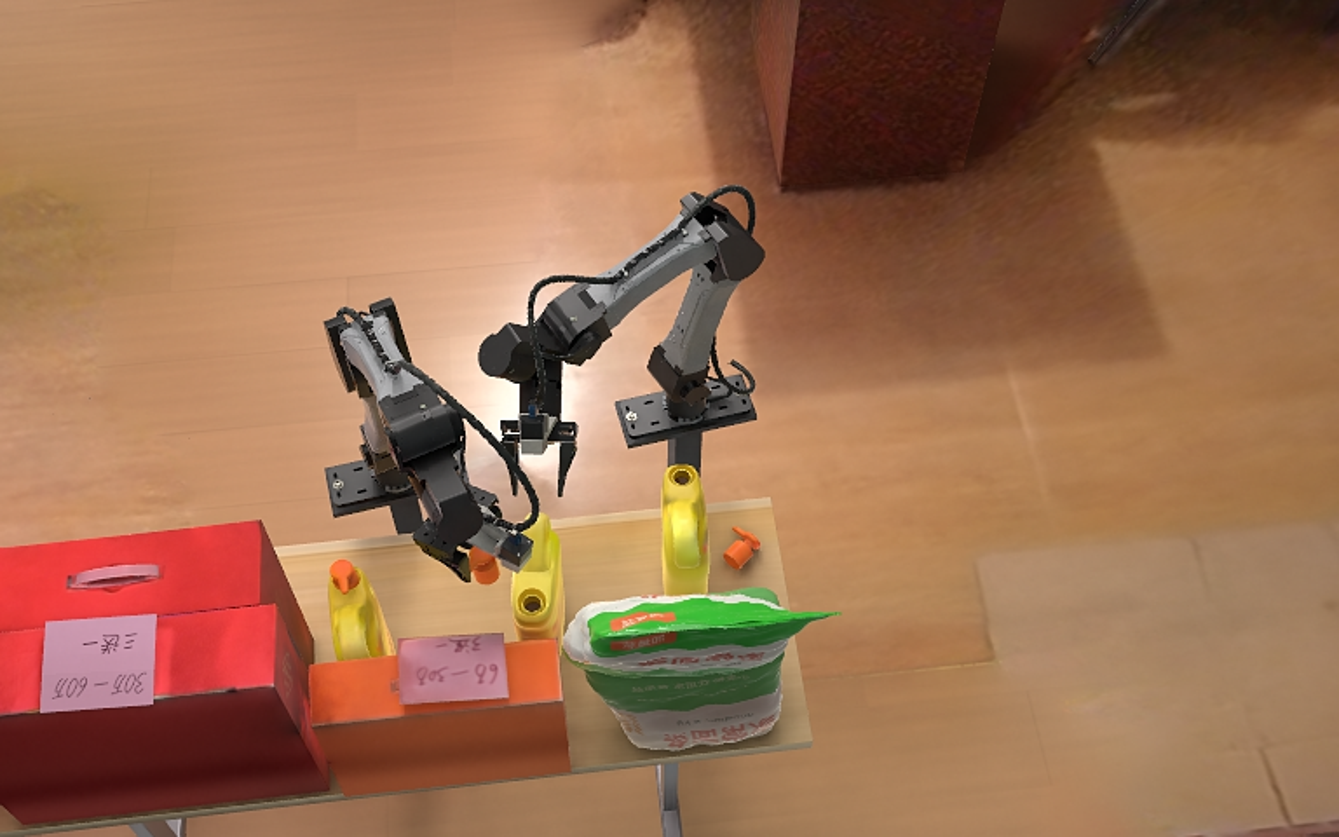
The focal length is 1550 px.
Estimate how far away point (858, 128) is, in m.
3.485
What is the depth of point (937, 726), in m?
2.902
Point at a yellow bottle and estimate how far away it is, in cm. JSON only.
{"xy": [686, 564], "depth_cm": 209.1}
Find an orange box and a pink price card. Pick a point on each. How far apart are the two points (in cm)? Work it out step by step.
Orange box: pixel (454, 740), depth ~ 198.3 cm
Pink price card: pixel (121, 658), depth ~ 180.6 cm
Offset across the image ~ 38.7 cm
Depth offset = 198.3 - 180.6 = 17.7 cm
Straight-line distance = sqrt(offset across the image**2 + depth offset**2) = sqrt(38.7**2 + 17.7**2) = 42.6 cm
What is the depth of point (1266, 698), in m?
2.938
